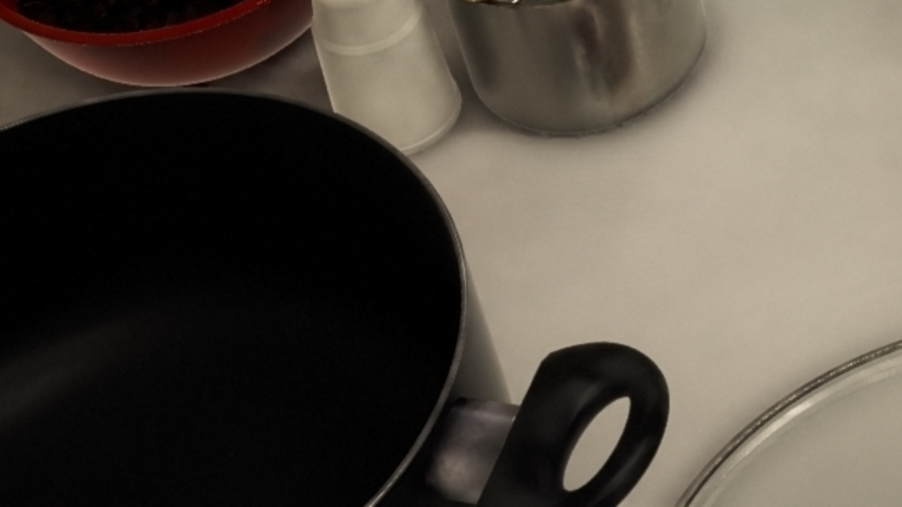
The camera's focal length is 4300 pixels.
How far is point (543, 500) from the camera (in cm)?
125.7
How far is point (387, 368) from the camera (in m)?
1.451
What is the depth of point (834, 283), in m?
1.451
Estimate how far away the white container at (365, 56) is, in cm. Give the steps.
Real size ≈ 4.2 cm
Opposite edges: (323, 74), (432, 28)
Size in the image = √((432 - 323)² + (74 - 28)²) = 118 px
Distance = focal length · real size / size in the image = 4300 · 4.2 / 118 = 153.1 cm
